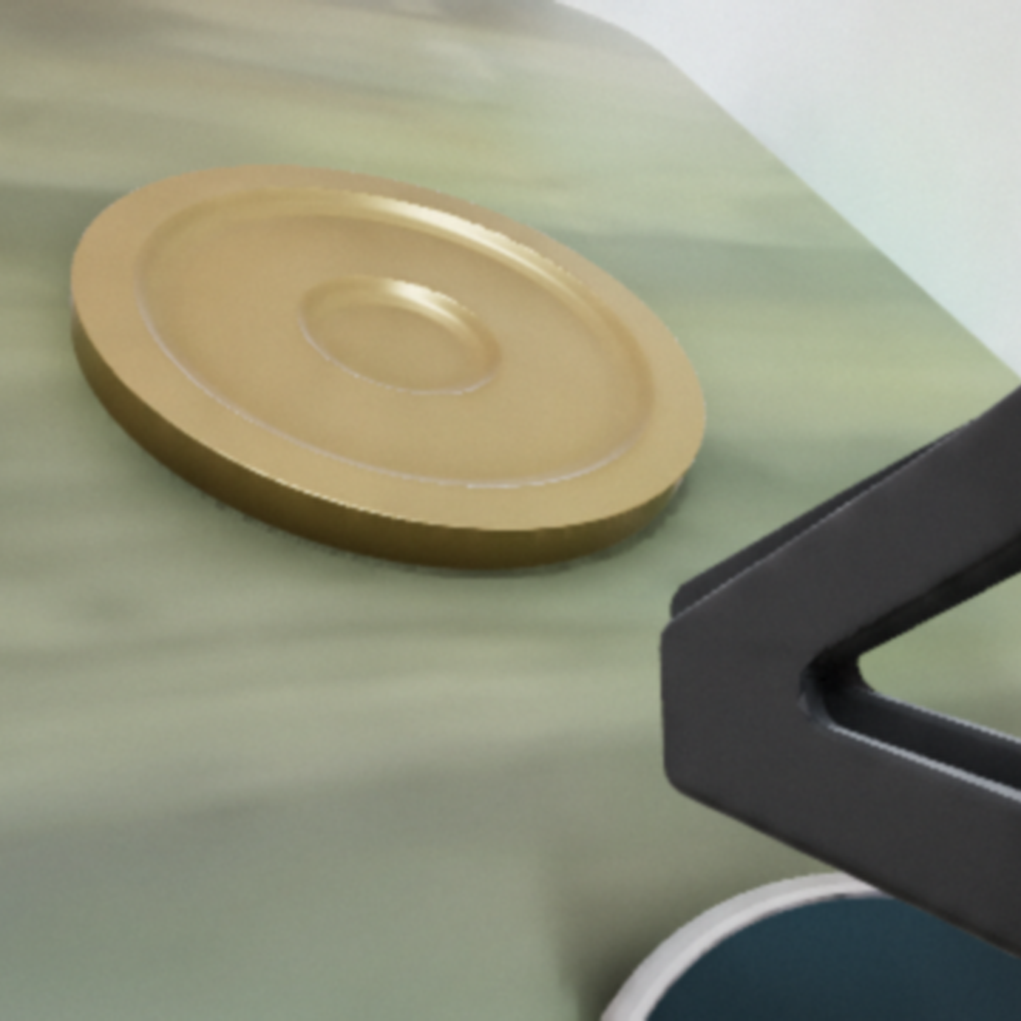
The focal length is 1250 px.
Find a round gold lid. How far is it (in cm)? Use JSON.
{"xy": [313, 321], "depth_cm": 21.9}
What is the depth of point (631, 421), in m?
0.217
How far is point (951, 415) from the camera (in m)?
0.269
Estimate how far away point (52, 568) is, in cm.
16.2
